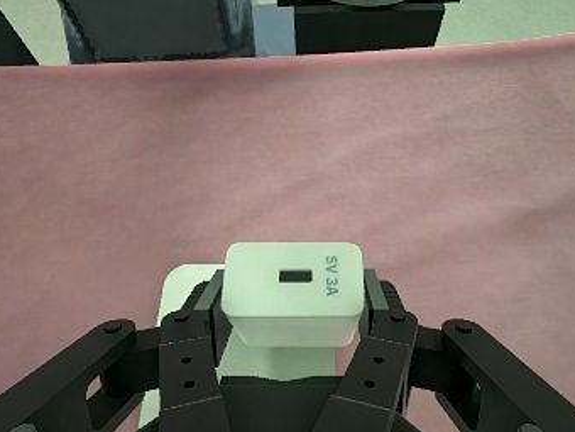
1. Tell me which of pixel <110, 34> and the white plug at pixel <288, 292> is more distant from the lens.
pixel <110, 34>
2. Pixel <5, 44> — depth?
0.54 m
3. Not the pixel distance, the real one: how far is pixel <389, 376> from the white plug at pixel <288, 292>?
0.06 m
